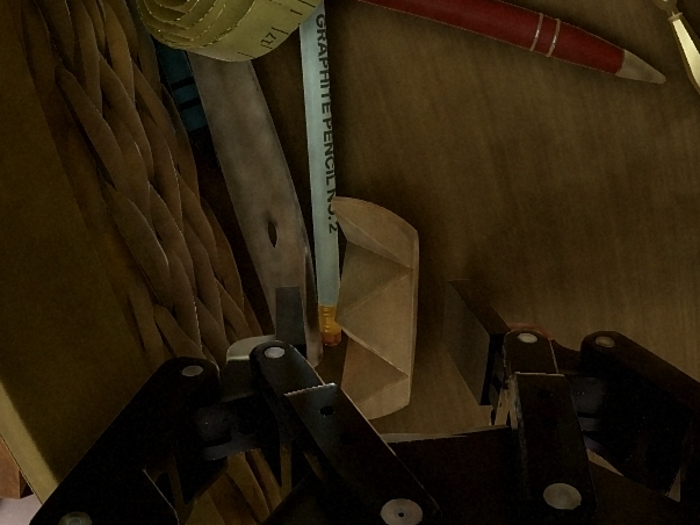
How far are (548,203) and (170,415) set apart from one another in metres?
0.13

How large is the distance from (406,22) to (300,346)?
9.8 centimetres

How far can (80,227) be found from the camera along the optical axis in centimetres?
12.7

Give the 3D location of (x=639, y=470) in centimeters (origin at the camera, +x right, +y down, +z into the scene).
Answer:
(6.7, 4.7, 11.7)

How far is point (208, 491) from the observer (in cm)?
15.5

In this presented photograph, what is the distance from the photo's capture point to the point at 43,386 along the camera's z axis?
10.4cm

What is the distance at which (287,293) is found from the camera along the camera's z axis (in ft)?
0.53

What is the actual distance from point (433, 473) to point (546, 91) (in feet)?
0.39

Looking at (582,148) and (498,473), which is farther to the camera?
(582,148)

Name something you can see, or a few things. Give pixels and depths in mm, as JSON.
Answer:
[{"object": "yellow tape measure", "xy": [249, 2], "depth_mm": 135}]

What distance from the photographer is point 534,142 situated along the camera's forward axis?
6.57 inches

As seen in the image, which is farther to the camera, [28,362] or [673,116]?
[673,116]

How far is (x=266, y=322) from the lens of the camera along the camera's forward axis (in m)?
0.20

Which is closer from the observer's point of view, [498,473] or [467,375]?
[498,473]

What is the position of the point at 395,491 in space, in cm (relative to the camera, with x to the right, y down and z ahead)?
(0.7, 3.3, 8.0)

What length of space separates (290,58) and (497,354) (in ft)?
0.35

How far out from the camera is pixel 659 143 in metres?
0.16

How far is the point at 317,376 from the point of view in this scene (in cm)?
11.7
